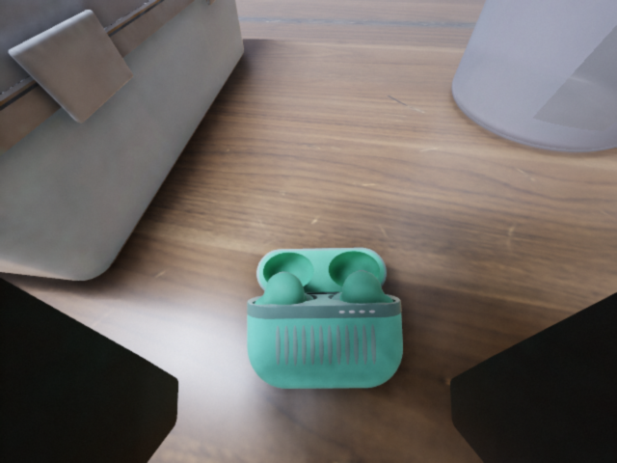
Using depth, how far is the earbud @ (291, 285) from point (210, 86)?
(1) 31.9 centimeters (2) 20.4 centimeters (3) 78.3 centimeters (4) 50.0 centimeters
(2) 20.4 centimeters
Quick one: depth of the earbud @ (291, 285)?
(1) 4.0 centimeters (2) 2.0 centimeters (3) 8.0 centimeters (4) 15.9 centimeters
(3) 8.0 centimeters
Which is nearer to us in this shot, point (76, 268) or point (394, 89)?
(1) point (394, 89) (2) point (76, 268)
(2) point (76, 268)
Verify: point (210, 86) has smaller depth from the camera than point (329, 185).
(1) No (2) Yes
(1) No
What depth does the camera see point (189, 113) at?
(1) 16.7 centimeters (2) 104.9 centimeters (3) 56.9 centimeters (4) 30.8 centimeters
(1) 16.7 centimeters
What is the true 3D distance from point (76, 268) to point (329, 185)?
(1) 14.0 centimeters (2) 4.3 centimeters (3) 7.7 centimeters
(1) 14.0 centimeters
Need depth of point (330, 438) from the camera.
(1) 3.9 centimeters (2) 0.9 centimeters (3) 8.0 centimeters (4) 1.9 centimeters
(3) 8.0 centimeters
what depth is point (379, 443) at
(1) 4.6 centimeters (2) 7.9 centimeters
(2) 7.9 centimeters
